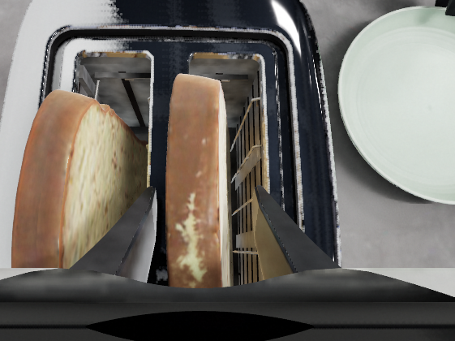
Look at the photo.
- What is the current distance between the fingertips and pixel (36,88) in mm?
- about 91 mm
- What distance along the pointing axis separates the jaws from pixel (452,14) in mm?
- about 254 mm
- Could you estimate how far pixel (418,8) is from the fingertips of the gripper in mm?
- about 345 mm
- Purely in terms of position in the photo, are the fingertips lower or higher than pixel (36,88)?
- lower
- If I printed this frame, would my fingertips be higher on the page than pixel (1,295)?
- yes
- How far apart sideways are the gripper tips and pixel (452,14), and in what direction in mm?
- right: 239 mm
